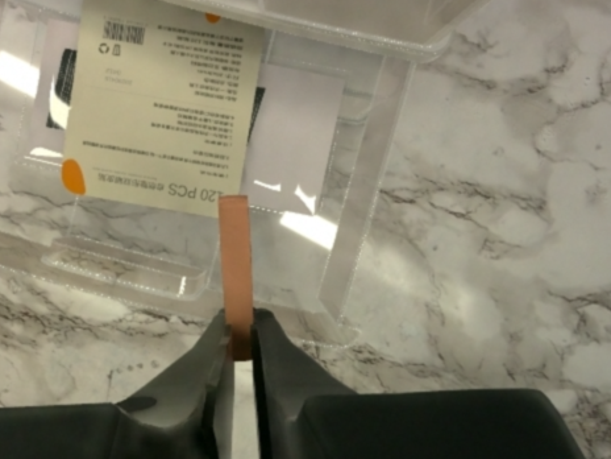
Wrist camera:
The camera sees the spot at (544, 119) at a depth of 32.3 centimeters.
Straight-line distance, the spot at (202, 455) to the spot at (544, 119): 33.8 centimeters.
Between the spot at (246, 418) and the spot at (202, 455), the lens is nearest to the spot at (202, 455).
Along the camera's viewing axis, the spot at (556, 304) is 33.2 centimeters out.
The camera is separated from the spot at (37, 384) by 29.9 centimeters.
